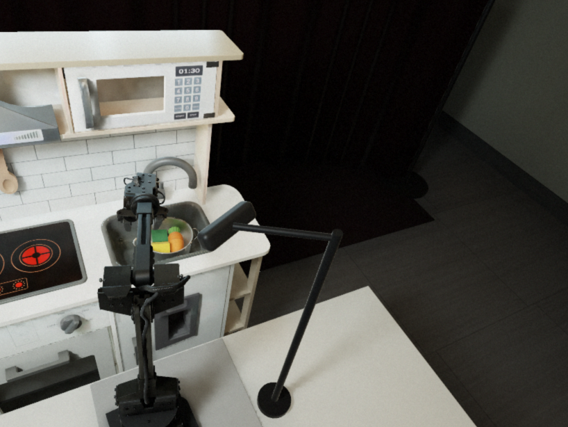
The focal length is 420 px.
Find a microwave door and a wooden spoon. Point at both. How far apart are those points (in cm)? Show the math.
Microwave door: pixel (147, 101), depth ≈ 80.7 cm
Wooden spoon: pixel (9, 185), depth ≈ 86.8 cm
Difference across the image ≈ 34.1 cm
Depth difference = 86.8 − 80.7 = 6.1 cm
Distance = √(difference across the image² + depth difference²) = √(34.1² + 6.1²) = 34.6 cm
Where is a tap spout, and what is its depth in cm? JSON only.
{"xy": [156, 163], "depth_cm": 96.2}
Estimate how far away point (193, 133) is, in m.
1.01
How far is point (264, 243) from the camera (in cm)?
102.1
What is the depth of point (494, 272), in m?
1.91
